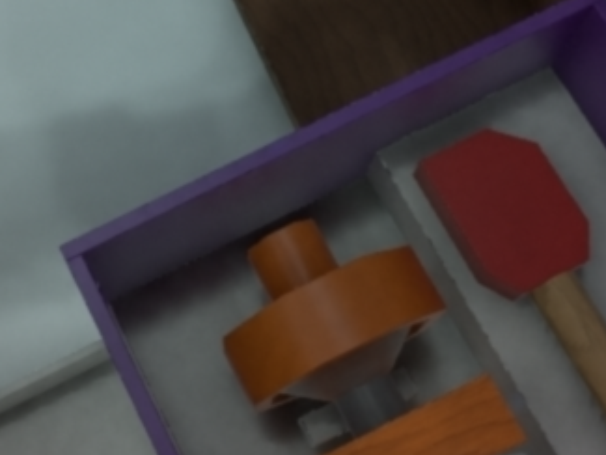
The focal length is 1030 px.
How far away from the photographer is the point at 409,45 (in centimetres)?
36.8

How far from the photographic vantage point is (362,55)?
1.200ft

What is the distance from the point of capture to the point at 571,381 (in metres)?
0.263

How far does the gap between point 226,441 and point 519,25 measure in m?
0.126

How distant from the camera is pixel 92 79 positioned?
36.8 centimetres

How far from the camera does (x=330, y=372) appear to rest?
24.1cm

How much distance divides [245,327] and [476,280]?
6.3 cm

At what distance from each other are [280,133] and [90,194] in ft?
0.231

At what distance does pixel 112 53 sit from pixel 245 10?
0.166ft

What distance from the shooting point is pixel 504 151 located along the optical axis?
10.46 inches

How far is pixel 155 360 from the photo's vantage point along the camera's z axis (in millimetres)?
276

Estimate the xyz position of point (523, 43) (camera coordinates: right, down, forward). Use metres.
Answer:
(0.051, -0.043, 0.253)

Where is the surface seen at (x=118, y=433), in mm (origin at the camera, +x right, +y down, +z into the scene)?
(-59, 66, 326)

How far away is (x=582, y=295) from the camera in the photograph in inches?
10.16

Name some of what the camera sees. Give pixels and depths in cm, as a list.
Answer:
- spatula (523, 193): 26.3 cm
